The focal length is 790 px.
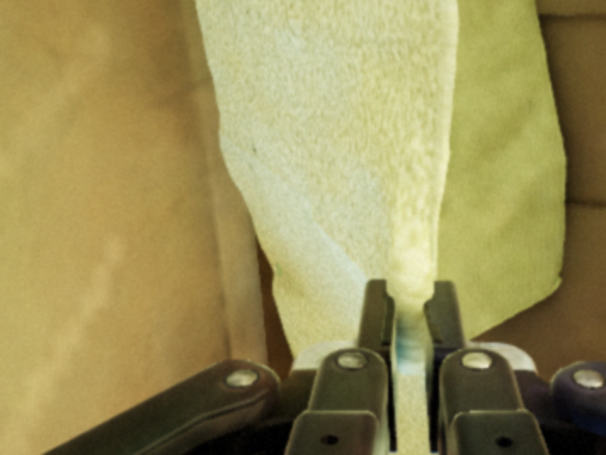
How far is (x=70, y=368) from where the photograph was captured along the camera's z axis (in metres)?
0.339

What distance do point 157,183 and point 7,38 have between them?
89 millimetres

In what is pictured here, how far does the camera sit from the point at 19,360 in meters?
0.319

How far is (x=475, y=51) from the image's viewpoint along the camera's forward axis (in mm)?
394

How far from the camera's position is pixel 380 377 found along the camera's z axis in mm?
129

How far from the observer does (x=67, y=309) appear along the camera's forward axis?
334 millimetres

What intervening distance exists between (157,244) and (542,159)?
20.4 cm

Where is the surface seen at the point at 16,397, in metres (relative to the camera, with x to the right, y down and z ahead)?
(-0.109, 0.066, 0.320)

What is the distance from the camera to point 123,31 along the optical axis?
0.336m

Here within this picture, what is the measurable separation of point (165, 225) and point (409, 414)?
139mm

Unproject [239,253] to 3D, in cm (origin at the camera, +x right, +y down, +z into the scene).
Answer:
(-3.2, 1.3, 41.3)

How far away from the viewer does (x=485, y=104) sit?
1.306 feet

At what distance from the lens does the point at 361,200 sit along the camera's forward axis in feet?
0.702

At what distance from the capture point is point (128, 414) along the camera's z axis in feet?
0.402

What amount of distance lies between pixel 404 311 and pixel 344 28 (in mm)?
83

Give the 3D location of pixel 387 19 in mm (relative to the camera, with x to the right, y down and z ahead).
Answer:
(20, -49, 185)
